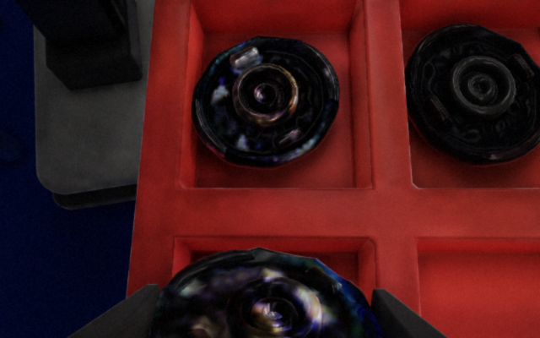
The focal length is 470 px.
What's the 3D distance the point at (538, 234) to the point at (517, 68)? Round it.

6 cm

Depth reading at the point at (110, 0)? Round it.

64 cm

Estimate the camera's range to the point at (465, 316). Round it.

15 cm

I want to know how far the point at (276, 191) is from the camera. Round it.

14 cm

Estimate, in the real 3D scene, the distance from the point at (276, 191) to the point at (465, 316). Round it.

7 cm

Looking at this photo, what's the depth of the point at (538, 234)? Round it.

14 cm

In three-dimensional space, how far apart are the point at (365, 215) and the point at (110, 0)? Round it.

61 cm

